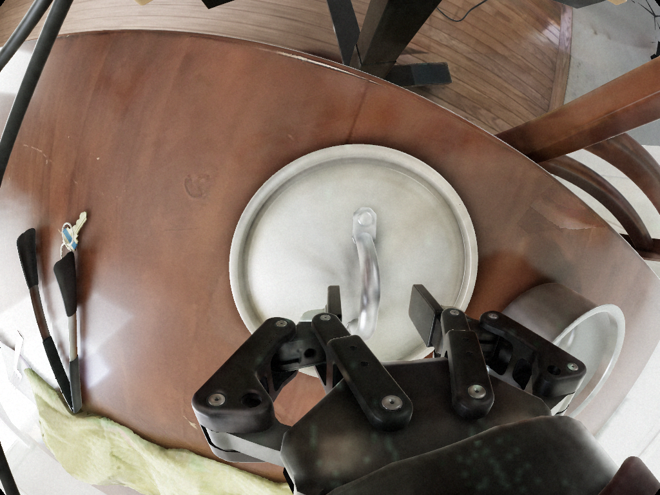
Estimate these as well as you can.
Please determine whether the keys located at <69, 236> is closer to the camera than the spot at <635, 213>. yes
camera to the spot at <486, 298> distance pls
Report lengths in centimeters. About 22.0 cm.
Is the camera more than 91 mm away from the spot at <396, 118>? yes
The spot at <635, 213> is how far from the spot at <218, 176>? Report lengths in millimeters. It comes to 539 mm.
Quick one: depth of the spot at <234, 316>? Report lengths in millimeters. Close to 219 mm.
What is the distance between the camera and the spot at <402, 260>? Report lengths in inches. Close to 7.7 in.
